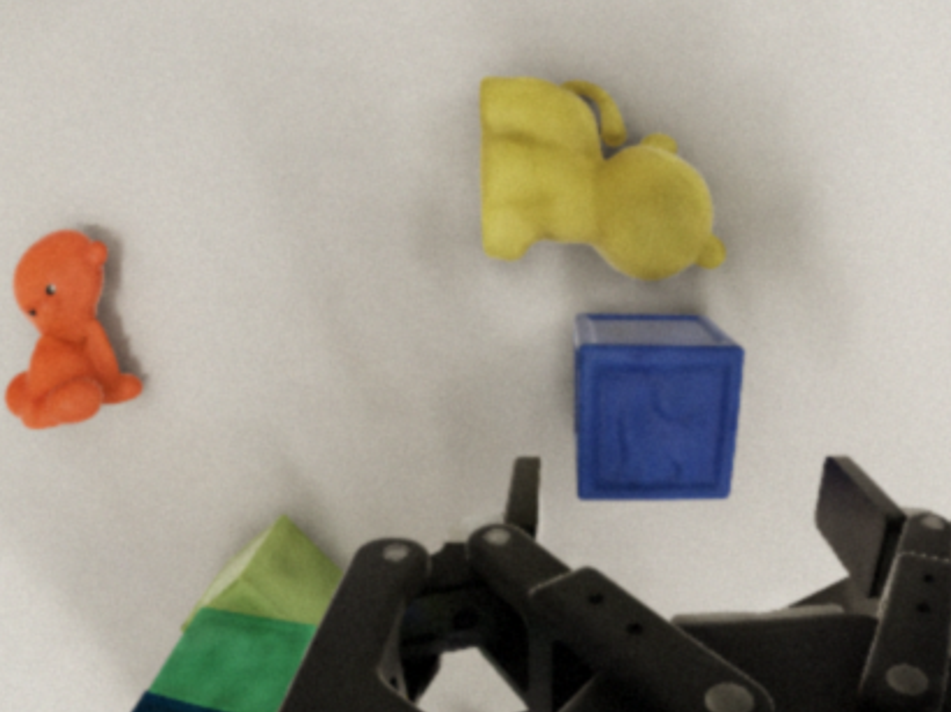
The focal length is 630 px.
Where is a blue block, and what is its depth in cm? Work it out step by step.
Position in the image: (659, 441)
Opposite edges: (572, 407), (739, 407)
Apparent size = 739 - 572 = 167 px
Real size: about 5.4 cm
Depth = focal length * real size / apparent size = 630 * 5.4 / 167 = 20.4 cm
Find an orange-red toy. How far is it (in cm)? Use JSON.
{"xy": [68, 362], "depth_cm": 20.7}
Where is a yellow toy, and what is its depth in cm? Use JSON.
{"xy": [548, 177], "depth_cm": 19.7}
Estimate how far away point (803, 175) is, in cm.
22.6
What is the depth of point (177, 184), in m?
0.22
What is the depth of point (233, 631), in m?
0.22
